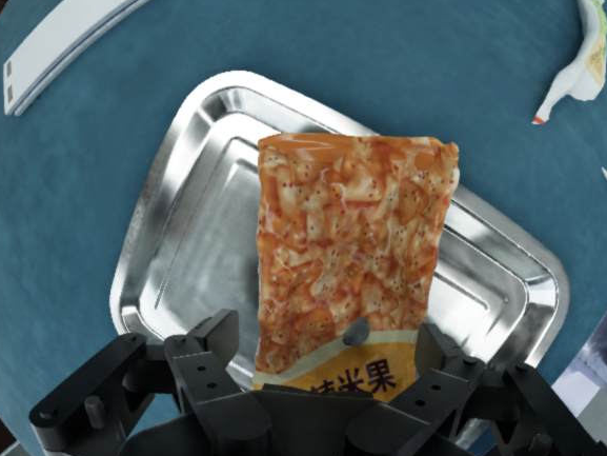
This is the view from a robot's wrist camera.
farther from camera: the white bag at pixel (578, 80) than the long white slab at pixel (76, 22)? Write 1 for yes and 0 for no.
0

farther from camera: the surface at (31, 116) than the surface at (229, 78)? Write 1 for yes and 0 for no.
1

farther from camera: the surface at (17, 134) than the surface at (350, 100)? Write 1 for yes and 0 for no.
1

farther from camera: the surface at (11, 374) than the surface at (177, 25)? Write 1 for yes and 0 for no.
1

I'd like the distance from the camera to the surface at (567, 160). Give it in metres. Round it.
0.14 m

